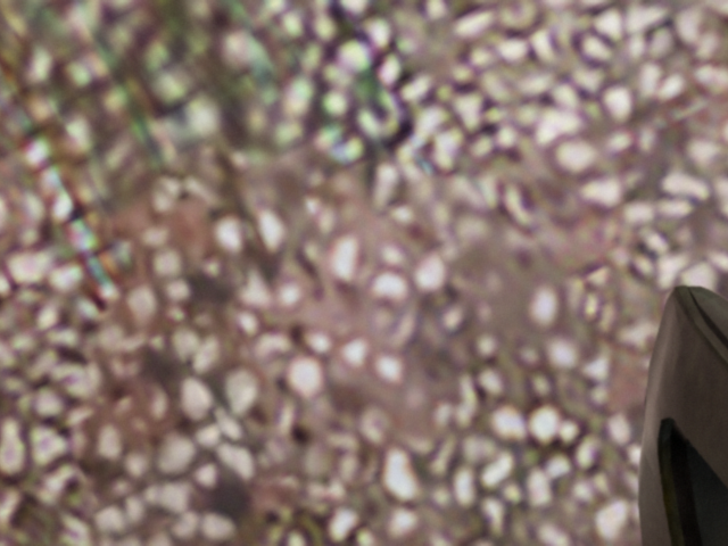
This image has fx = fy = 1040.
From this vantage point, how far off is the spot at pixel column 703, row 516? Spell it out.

Eighty-nine millimetres

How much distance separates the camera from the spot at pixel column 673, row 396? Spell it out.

Eighty-nine millimetres

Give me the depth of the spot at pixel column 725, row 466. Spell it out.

Seventy-eight millimetres

